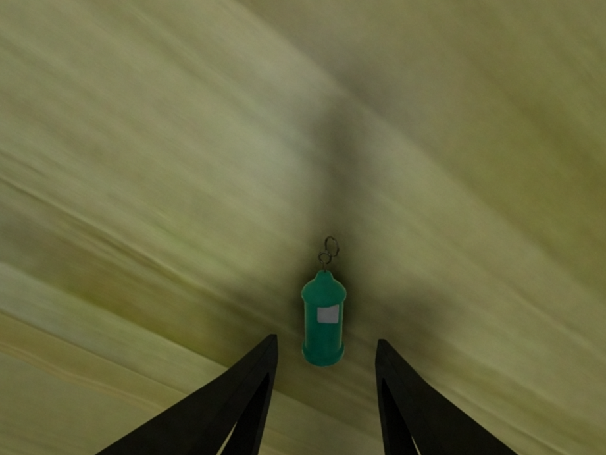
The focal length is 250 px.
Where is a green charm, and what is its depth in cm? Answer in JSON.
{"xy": [319, 291], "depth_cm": 9.5}
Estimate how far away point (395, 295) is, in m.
0.114
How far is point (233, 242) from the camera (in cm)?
10.5
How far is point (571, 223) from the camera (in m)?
0.099
